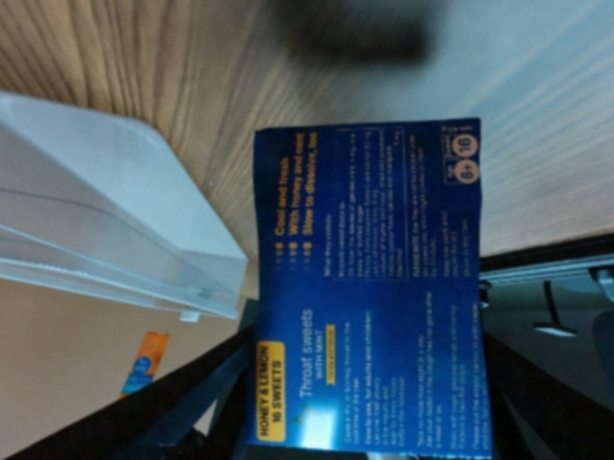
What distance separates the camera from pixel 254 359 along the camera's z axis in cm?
8.3

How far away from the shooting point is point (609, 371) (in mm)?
817

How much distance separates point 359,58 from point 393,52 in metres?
0.014

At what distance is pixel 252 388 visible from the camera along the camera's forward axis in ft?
0.270

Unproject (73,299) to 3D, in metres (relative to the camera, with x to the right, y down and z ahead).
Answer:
(-0.590, 0.190, 0.760)

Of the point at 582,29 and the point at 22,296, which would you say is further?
the point at 22,296

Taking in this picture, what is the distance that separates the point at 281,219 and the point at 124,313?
0.895 metres

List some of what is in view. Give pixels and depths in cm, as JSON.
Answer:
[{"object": "clear plastic container", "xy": [116, 190], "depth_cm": 15.5}, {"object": "blue box", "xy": [409, 352], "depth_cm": 6.8}]

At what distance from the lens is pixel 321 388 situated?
0.075 meters

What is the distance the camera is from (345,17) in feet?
0.306

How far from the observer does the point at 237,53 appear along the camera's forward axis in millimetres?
119

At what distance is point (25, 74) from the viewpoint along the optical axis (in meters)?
0.167

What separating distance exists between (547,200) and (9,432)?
3.544ft

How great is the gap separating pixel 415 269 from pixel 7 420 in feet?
3.273

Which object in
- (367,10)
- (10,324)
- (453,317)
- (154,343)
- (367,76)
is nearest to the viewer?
(453,317)

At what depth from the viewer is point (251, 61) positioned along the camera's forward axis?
0.396 feet

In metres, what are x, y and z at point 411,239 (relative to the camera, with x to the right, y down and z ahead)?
(0.035, 0.003, 0.071)

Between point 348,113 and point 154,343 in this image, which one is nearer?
point 348,113
